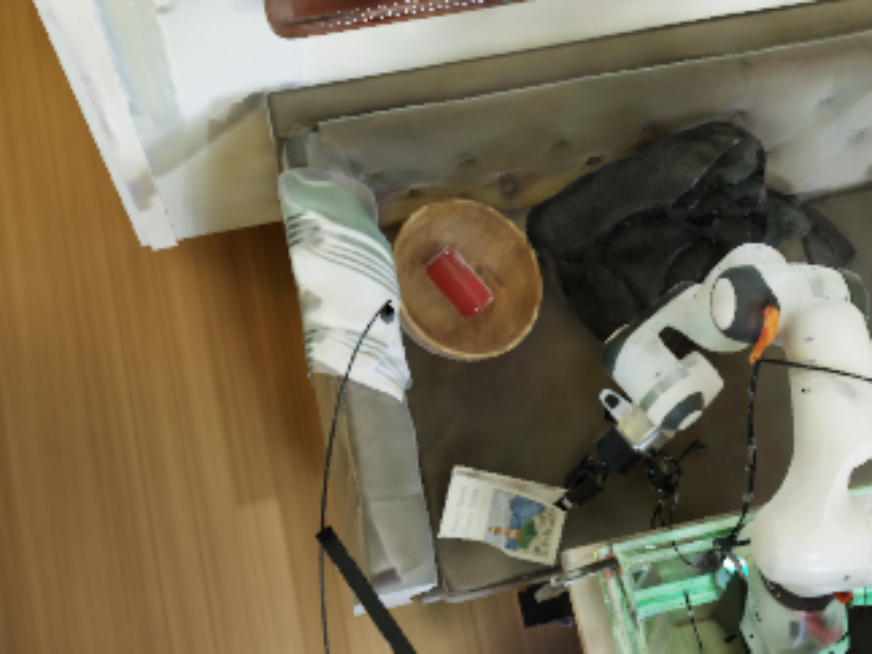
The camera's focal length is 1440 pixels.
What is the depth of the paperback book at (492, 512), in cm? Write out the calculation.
True size ≈ 19.5 cm
Edges: (445, 502), (561, 527)
Size in pixels = √((561 - 445)² + (527 - 502)²) = 119 px
Distance = focal length × true size / size in pixels = 1440 × 19.5 / 119 = 236.0 cm
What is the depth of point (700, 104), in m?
2.418
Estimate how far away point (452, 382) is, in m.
2.476
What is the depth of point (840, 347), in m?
1.796
